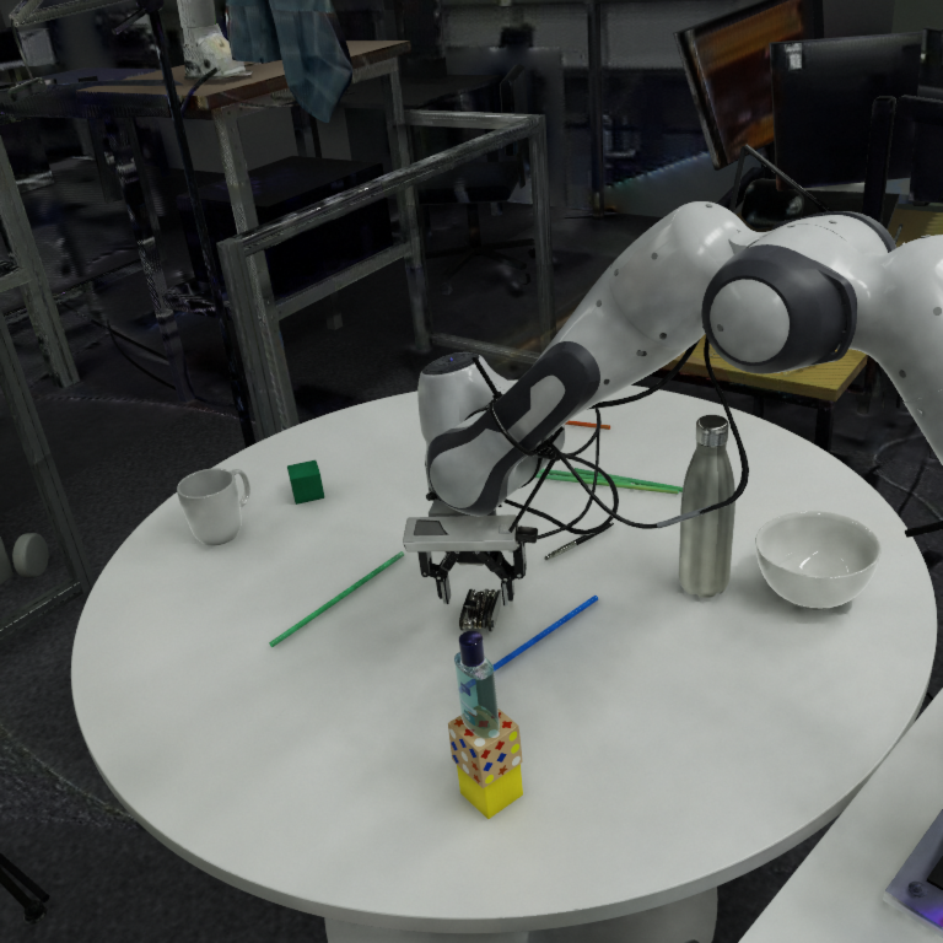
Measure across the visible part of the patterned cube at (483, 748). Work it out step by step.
Real size ≈ 7.5 cm
Endpoints: (451, 754), (520, 743)
Size in the image = √((520 − 451)² + (754 − 743)²) = 70 px
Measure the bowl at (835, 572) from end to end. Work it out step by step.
Real size ≈ 14.5 cm
Endpoints: (757, 560), (878, 560)
Size in the image = 878 − 757 = 121 px
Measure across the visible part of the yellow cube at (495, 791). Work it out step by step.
Real size ≈ 6.8 cm
Endpoints: (460, 792), (522, 791)
Size in the image = √((522 − 460)² + (792 − 791)²) = 62 px
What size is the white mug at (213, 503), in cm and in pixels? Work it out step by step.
Real size ≈ 12.2 cm
Endpoints: (213, 468), (213, 544)
Size in the image = 544 − 468 = 76 px
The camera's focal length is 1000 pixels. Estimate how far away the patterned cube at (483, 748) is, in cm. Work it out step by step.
Depth = focal length × real size / size in the image = 1000 × 7.5 / 70 = 107.1 cm
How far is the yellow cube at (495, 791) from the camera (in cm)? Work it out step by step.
Depth = focal length × real size / size in the image = 1000 × 6.8 / 62 = 109.7 cm
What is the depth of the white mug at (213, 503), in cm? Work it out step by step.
Depth = focal length × real size / size in the image = 1000 × 12.2 / 76 = 160.5 cm
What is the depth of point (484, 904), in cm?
97.1
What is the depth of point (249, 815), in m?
1.092
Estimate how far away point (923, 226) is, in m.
2.563
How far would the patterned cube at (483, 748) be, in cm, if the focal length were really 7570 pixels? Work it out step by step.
Depth = focal length × real size / size in the image = 7570 × 7.5 / 70 = 811.1 cm
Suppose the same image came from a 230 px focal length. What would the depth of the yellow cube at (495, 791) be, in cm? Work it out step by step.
Depth = focal length × real size / size in the image = 230 × 6.8 / 62 = 25.2 cm
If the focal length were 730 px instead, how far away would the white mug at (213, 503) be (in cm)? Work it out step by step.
Depth = focal length × real size / size in the image = 730 × 12.2 / 76 = 117.2 cm
